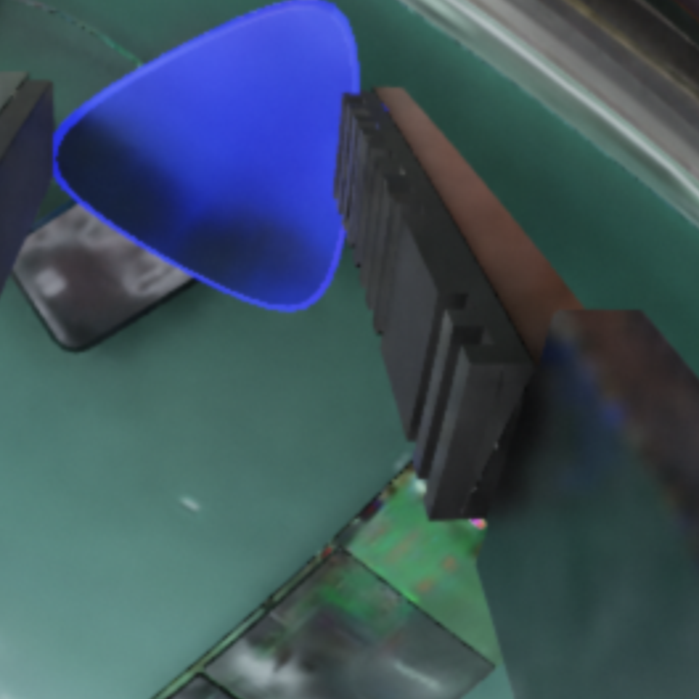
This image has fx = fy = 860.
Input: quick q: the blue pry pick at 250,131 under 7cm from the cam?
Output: No.
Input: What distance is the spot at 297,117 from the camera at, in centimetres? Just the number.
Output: 9.1
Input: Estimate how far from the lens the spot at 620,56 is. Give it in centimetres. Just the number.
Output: 15.4
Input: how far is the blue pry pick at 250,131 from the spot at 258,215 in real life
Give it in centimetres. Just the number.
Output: 1.0
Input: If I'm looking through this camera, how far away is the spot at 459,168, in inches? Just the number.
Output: 2.9
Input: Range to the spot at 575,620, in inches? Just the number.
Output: 1.6
